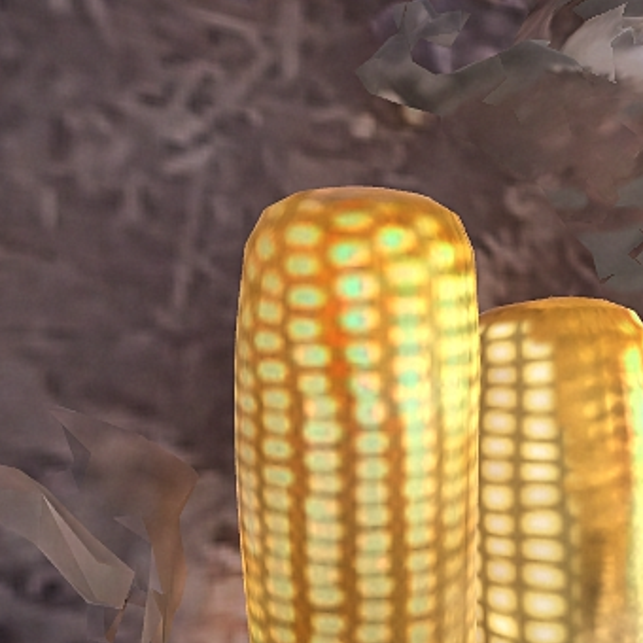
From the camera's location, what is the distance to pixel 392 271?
14.1 cm

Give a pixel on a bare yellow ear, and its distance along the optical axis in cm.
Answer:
(379, 526), 14.4 cm

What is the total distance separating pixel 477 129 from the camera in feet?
0.721

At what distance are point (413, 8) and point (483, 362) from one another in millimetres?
108

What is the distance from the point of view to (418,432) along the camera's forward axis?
0.144 meters

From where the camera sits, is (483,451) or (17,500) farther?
(483,451)

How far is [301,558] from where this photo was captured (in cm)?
14.7

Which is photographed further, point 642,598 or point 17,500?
point 642,598

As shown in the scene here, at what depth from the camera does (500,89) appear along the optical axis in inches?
7.71

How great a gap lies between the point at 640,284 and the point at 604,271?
0.012 metres

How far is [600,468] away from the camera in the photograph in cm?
16.5

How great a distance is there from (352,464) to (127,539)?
0.059 metres

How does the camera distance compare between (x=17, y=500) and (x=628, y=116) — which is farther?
(x=628, y=116)

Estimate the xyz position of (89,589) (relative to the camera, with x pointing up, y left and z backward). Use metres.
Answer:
(-0.036, 0.031, -0.099)

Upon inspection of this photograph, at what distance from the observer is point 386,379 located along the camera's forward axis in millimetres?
141

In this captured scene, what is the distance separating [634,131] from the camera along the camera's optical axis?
185mm

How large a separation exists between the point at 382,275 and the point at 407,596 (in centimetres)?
6.6

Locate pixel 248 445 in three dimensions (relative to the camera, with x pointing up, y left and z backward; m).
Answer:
(-0.026, 0.015, -0.154)
